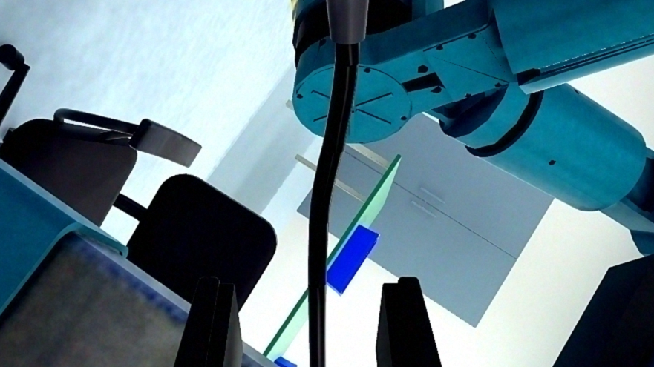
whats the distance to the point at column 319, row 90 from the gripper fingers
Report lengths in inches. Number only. 9.6
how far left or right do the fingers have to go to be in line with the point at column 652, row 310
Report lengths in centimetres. right: 25.3
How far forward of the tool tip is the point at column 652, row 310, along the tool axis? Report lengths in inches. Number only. 8.1
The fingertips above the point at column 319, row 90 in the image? no
